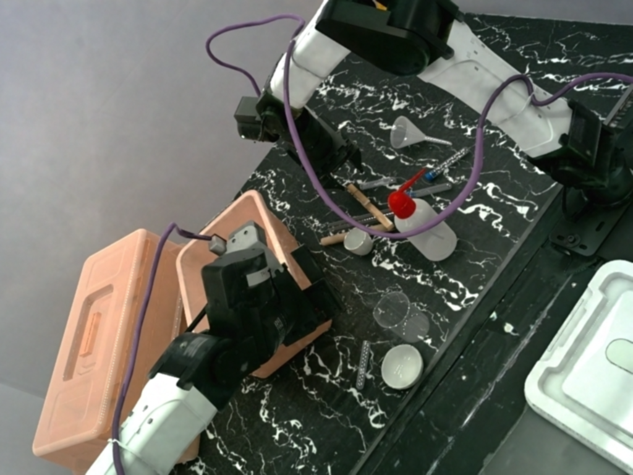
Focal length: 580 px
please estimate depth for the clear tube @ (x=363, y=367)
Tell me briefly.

Somewhere near 35.5 inches.

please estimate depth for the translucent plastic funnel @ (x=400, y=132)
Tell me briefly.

Somewhere near 41.9 inches.

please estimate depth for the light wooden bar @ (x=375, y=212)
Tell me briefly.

Somewhere near 40.5 inches.

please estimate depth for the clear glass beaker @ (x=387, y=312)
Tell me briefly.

Somewhere near 34.5 inches.

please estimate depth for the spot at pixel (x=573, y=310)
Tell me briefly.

Somewhere near 29.0 inches.

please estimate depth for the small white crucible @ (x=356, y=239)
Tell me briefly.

Somewhere near 41.0 inches.

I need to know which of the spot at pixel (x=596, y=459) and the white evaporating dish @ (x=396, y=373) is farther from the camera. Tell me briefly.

The white evaporating dish @ (x=396, y=373) is farther.

